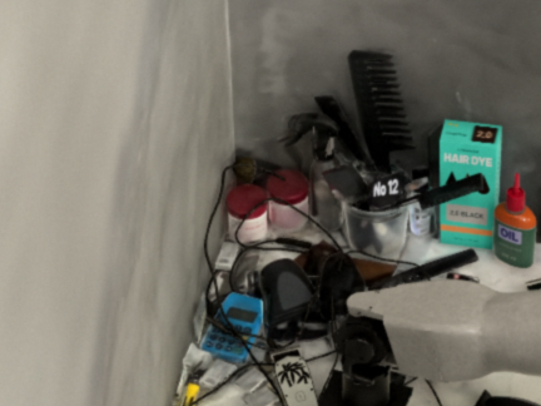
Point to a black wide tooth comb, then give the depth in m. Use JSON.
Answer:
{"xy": [367, 114], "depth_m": 4.002}

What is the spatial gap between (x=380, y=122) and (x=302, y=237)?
215mm

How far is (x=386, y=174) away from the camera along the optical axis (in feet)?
13.27

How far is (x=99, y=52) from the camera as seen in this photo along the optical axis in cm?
324.2

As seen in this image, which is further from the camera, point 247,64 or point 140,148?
point 247,64

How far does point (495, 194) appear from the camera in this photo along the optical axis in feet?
13.19

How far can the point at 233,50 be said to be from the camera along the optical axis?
3998 mm

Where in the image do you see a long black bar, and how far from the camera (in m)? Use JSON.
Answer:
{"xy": [456, 260], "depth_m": 4.066}

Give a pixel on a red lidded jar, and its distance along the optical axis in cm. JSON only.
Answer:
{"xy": [277, 188], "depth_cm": 409.4}

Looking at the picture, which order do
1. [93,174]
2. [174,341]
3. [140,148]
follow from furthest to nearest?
1. [174,341]
2. [140,148]
3. [93,174]

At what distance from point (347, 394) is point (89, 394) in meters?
0.44

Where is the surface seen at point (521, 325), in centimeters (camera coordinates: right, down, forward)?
(29.0, 14.1, 353.7)

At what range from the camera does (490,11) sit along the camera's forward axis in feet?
12.65

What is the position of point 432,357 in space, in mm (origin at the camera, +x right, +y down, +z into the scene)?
(190, 182, 3602)

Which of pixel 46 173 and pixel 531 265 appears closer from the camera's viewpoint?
pixel 46 173

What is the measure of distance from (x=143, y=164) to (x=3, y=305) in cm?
59.2

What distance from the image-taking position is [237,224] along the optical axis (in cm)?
408.3

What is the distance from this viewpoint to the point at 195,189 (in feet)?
12.78

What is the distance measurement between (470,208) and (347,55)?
26.8cm

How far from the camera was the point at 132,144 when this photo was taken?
3463 millimetres
